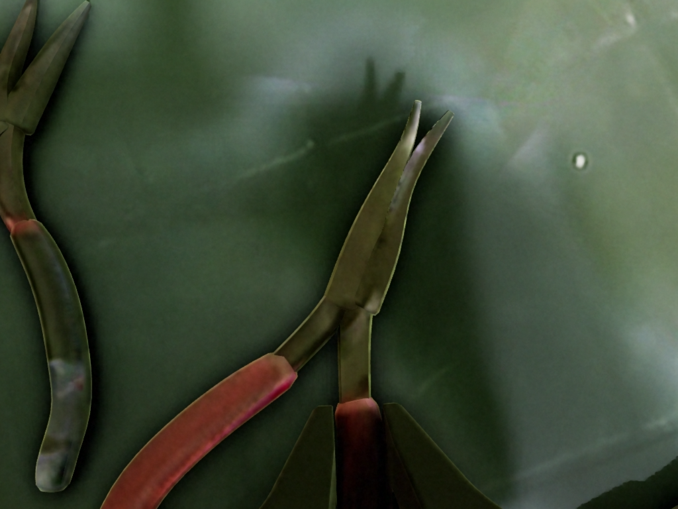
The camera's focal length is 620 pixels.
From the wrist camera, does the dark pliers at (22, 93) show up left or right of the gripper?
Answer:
Left
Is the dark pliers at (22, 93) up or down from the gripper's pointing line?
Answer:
Up
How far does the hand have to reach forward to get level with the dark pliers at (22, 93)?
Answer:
2.3 inches
